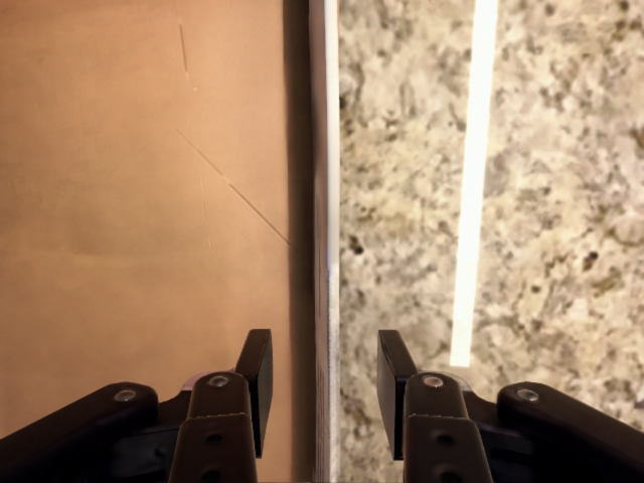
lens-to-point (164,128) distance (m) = 0.185
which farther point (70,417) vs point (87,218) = point (87,218)
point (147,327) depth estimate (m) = 0.197
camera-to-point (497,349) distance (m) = 0.201
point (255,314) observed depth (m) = 0.196
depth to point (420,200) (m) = 0.192
